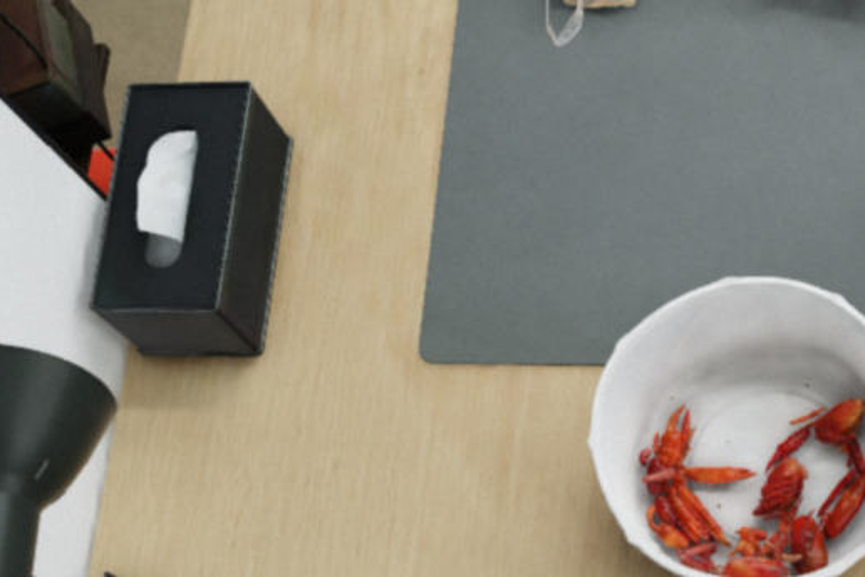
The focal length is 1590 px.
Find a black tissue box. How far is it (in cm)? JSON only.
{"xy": [163, 299], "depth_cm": 124.3}
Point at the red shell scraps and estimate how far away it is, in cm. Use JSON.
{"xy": [785, 482], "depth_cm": 115.4}
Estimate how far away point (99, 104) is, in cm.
162.3
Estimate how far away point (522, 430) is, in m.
1.26
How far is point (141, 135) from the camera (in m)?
1.29
